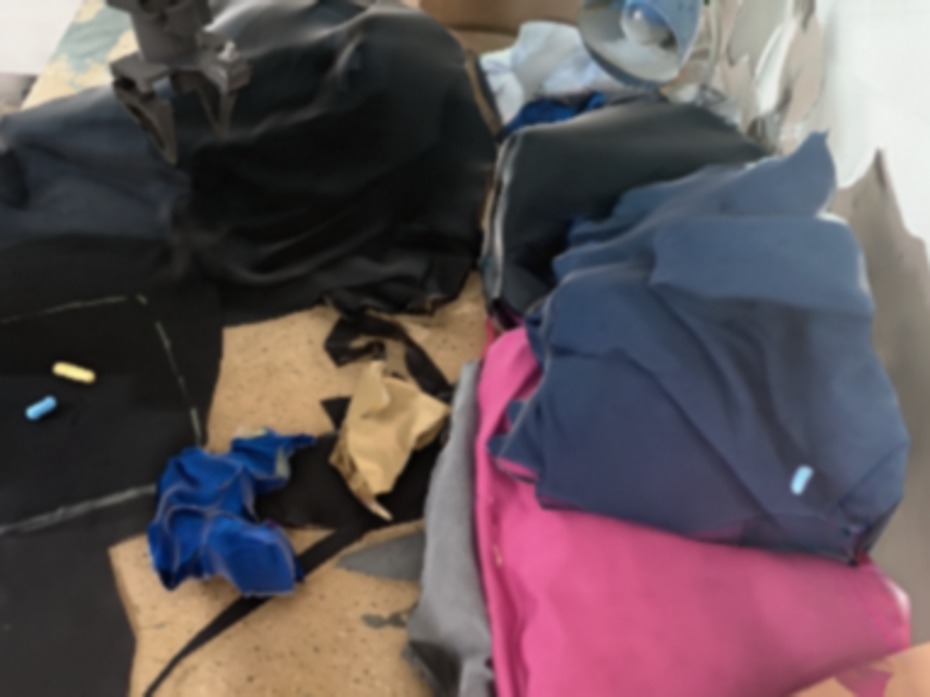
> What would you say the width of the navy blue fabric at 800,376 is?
258 mm
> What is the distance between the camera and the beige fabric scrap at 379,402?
The depth is 811 mm.
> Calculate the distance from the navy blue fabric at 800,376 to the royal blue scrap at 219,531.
I'd say 428 mm.
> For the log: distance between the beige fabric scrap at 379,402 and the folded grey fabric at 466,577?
Around 185 mm.
